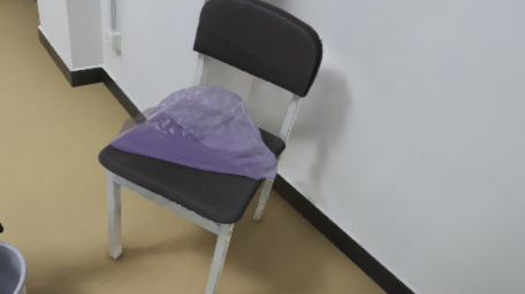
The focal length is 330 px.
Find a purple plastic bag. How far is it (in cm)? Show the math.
Pixel: (212, 110)
Opposite edges: (190, 167), (208, 85)
Span in pixels = sqrt((208 - 190)**2 + (167 - 85)**2) = 84 px
Actual span ~ 23.4 cm
Depth = focal length * actual span / span in pixels = 330 * 23.4 / 84 = 91.9 cm
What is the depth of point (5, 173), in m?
1.17
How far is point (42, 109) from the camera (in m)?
1.47
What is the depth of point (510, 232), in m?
0.86
